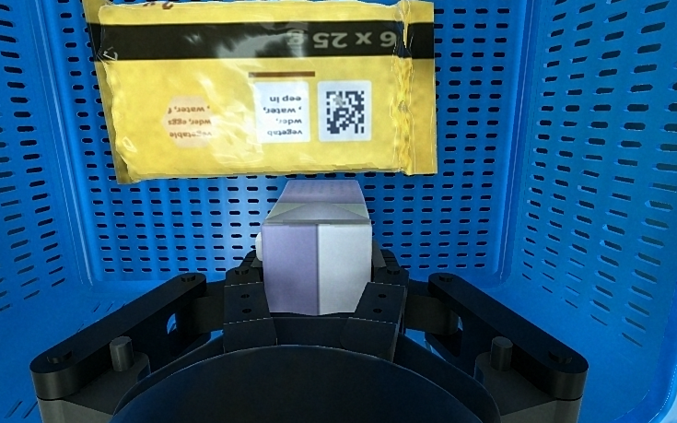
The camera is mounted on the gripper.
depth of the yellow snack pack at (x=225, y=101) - 16 cm
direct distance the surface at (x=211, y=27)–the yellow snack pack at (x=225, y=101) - 3 cm
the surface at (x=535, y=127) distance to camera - 22 cm
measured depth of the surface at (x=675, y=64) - 15 cm
